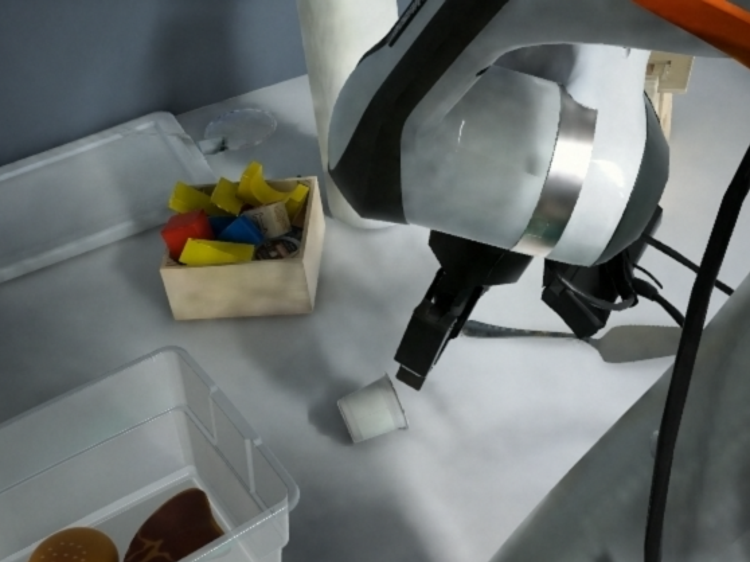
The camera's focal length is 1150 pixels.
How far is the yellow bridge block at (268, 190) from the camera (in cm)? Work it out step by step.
Physical span ≈ 6.4 cm
Opposite edges: (240, 177), (302, 206)
Span in the image = √((302 - 240)² + (206 - 177)²) = 68 px
Depth = focal length × physical span / span in the image = 1150 × 6.4 / 68 = 108.2 cm
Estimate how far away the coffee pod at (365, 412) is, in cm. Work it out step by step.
Physical span ≈ 4.6 cm
Opposite edges: (344, 422), (398, 398)
Span in the image = √((398 - 344)² + (422 - 398)²) = 59 px
Depth = focal length × physical span / span in the image = 1150 × 4.6 / 59 = 89.7 cm
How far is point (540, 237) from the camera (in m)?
0.619
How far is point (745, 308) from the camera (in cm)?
33.5
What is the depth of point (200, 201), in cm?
110.2
